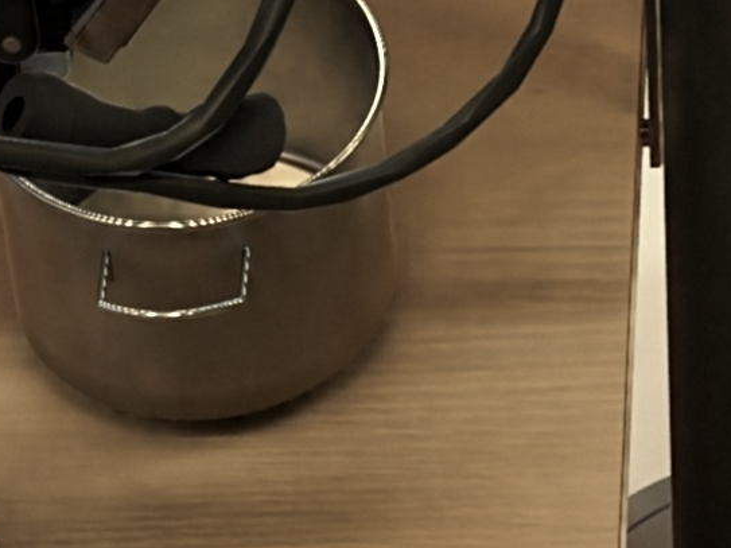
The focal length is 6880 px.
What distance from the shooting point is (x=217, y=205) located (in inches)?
55.45

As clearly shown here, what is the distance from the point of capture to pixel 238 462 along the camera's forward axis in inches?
62.42

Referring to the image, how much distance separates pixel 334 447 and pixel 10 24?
0.128 meters

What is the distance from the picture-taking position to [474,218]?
1.634 metres

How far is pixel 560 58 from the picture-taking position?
1670 millimetres

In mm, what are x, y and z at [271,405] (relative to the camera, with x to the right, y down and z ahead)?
(-22, 30, 1584)

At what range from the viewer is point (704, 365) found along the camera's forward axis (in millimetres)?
1723

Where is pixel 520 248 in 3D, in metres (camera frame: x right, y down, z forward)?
(0.037, -0.006, 1.626)

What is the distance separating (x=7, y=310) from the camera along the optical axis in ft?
5.336

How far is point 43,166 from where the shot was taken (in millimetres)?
1382

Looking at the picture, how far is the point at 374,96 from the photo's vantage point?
155.8 centimetres

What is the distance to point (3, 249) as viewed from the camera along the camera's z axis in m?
1.641

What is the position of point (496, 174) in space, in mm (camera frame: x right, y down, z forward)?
(31, -24, 1644)
